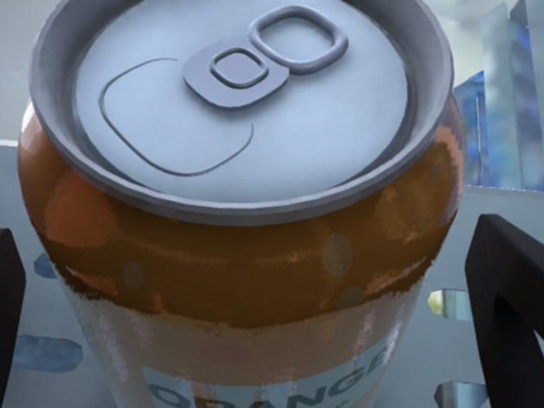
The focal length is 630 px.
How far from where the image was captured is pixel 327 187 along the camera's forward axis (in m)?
0.074

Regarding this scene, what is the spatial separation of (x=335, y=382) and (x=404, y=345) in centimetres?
9.0

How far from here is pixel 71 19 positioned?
8.7 cm

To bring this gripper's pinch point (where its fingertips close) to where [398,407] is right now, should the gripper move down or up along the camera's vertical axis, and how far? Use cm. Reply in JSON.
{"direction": "down", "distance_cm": 4.6}

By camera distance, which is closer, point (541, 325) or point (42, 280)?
point (541, 325)

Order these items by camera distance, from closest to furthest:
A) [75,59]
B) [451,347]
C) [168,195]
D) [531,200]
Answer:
1. [168,195]
2. [75,59]
3. [451,347]
4. [531,200]

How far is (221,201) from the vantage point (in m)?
0.072

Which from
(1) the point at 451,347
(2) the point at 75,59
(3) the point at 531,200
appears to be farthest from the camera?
(3) the point at 531,200

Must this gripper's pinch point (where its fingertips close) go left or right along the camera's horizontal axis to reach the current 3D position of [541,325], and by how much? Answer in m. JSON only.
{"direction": "right", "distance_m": 0.044}

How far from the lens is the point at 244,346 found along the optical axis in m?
0.077

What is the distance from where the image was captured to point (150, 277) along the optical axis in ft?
0.235

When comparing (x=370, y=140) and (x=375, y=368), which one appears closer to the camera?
(x=370, y=140)

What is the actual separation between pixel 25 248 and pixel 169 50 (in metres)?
0.129

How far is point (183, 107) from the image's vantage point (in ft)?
0.265

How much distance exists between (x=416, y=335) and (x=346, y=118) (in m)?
0.116

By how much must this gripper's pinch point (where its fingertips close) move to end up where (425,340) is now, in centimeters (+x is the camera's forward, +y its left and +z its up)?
(6.2, -4.9, -3.1)

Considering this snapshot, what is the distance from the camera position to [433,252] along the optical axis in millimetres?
82

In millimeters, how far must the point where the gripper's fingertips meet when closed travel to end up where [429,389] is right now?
83

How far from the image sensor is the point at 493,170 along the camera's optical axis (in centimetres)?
56.3

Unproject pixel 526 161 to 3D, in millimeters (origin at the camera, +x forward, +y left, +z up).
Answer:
(566, -223, 38)

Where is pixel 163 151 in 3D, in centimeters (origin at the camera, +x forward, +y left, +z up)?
(7.6, 1.3, 0.6)

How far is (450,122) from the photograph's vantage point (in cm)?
8.4

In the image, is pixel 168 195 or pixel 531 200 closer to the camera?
pixel 168 195

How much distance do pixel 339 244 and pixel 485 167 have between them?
664mm

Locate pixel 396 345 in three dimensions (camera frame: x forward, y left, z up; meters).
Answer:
(0.107, -0.021, -0.024)

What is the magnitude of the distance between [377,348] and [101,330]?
40mm

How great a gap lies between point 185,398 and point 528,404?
2.12 inches
